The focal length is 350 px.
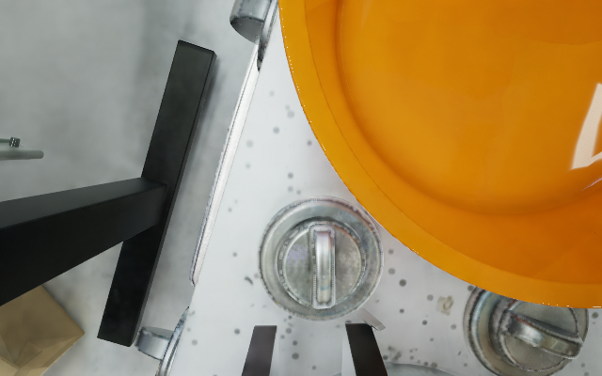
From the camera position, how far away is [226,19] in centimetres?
68.0

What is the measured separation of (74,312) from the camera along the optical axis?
735 millimetres

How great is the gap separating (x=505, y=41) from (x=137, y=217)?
555mm

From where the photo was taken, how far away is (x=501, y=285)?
8.7cm

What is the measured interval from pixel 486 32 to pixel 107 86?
0.738 meters

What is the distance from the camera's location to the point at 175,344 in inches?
7.28

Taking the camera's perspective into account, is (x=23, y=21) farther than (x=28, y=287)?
Yes

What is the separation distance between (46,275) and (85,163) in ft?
1.339

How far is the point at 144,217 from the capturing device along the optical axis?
1.912 ft

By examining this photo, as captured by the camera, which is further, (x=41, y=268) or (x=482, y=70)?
(x=41, y=268)

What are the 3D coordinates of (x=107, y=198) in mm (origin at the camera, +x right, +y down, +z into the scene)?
(-249, 14, 448)

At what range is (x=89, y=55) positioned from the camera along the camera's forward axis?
68.2cm

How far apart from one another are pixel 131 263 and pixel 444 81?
68.2 centimetres

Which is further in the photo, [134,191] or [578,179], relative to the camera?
[134,191]

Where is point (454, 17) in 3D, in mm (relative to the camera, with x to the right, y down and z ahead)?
(53, -59, 119)

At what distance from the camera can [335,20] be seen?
11.7 cm

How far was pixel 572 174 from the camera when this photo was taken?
0.416 feet

